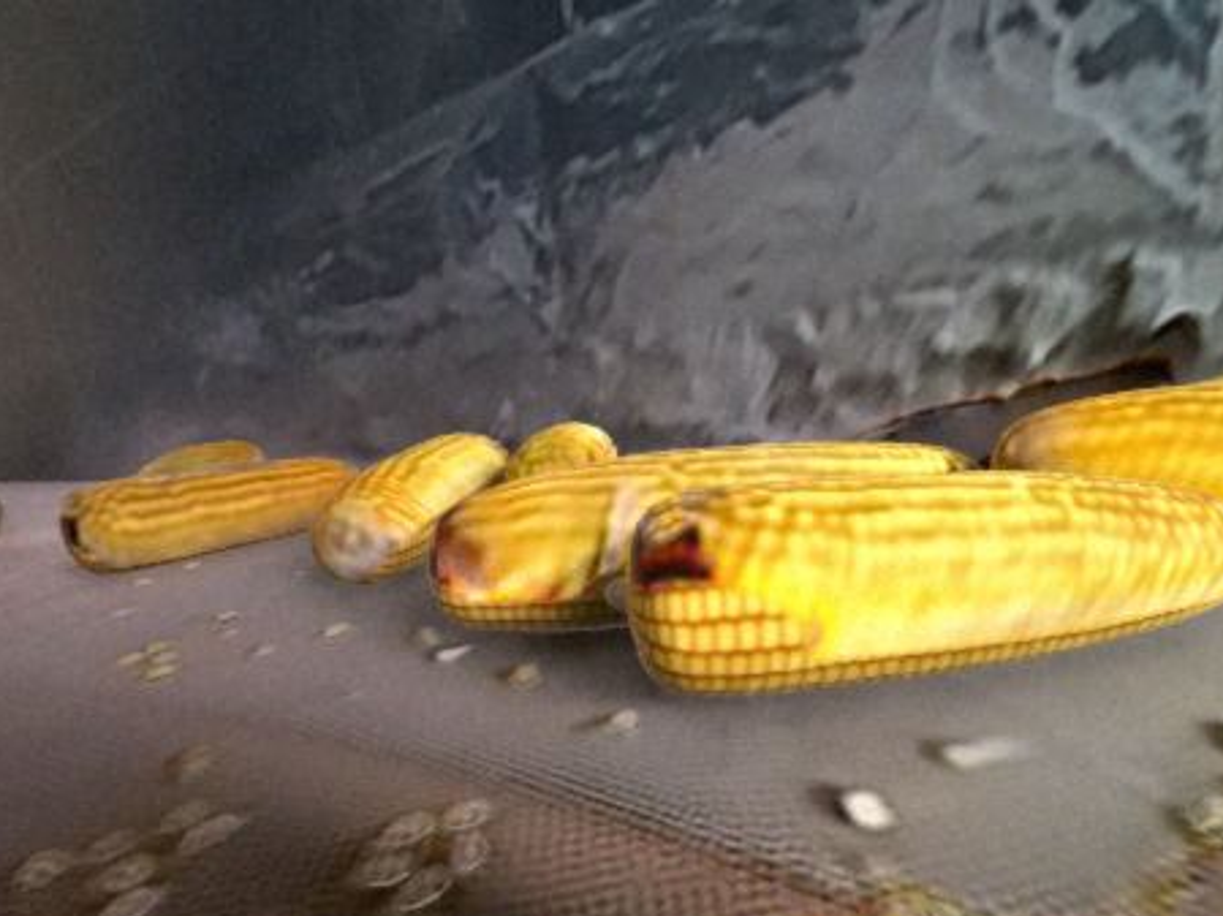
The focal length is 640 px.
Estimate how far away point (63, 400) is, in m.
1.094
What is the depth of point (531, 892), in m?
0.112
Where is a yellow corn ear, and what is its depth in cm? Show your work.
Location: (104, 515)
Opposite edges: (203, 467), (220, 551)
Apparent span = sqrt((220 - 203)^2 + (551 - 467)^2) = 86 px
Physical span ≈ 5.6 cm
Depth = focal length * physical span / apparent span = 640 * 5.6 / 86 = 41.7 cm
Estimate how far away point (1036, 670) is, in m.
0.161
